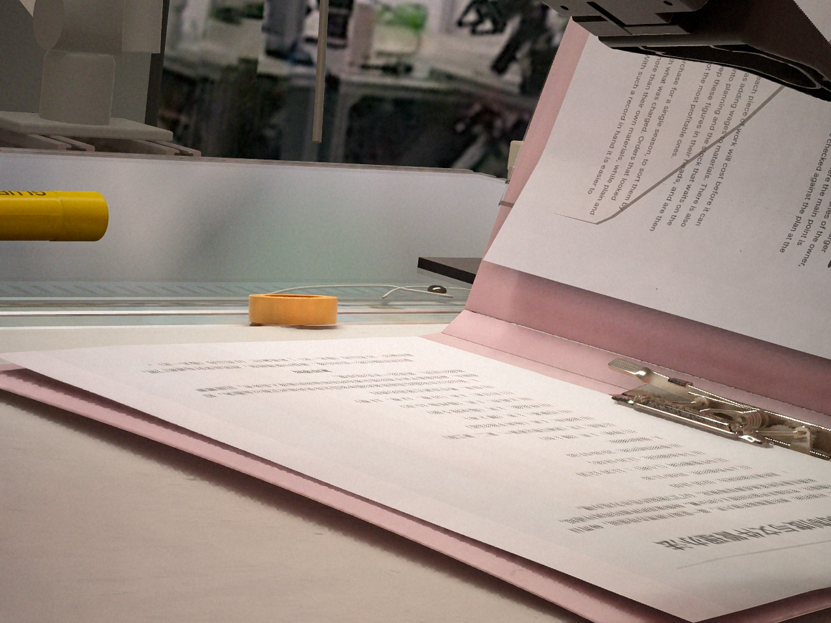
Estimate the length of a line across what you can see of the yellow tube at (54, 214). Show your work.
Actual size ≈ 2.5 cm
Opposite edges: (54, 190), (54, 241)
Size in pixels = 241 - 190 = 51 px
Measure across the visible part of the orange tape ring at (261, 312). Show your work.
Actual size ≈ 3.8 cm
Opposite edges: (248, 308), (337, 310)
Size in pixels = √((337 - 248)² + (310 - 308)²) = 89 px
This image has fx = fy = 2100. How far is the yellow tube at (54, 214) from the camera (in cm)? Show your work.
Depth = focal length × actual size / size in pixels = 2100 × 2.5 / 51 = 102.9 cm
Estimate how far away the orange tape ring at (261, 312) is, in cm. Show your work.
Depth = focal length × actual size / size in pixels = 2100 × 3.8 / 89 = 89.7 cm
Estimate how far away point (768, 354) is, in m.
0.797
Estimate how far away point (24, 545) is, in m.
0.538
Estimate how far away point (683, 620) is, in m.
0.529
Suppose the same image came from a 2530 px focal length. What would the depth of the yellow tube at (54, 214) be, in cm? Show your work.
Depth = focal length × actual size / size in pixels = 2530 × 2.5 / 51 = 124.0 cm
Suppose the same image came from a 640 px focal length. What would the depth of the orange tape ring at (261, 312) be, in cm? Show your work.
Depth = focal length × actual size / size in pixels = 640 × 3.8 / 89 = 27.3 cm
